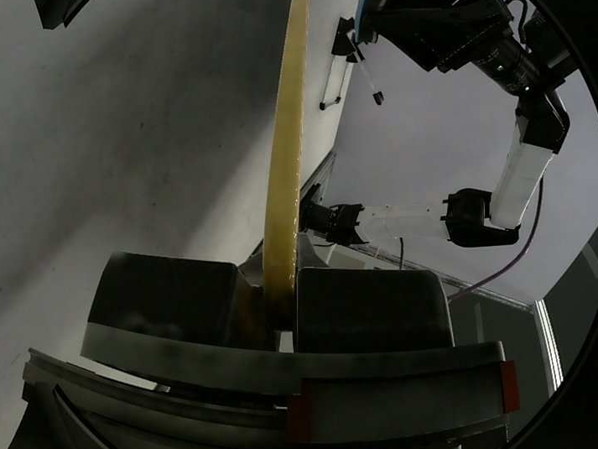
From where the picture was taken, the point at x=336, y=18 is about 0.383 meters away.
When the whiteboard stand at x=345, y=26 and the point at x=59, y=350 are compared by distance to the camera, the closer is the point at x=59, y=350.
Measured from the camera, the point at x=101, y=239 is 0.136 meters away.
From where the picture was taken, the point at x=510, y=65 is about 0.209 meters away.
The z-distance from the camera to the point at x=472, y=206 is 0.445 meters.
From where the picture was taken, the point at x=392, y=117 is about 0.773 meters away.
The camera is separated from the point at x=243, y=289 by 0.044 meters.
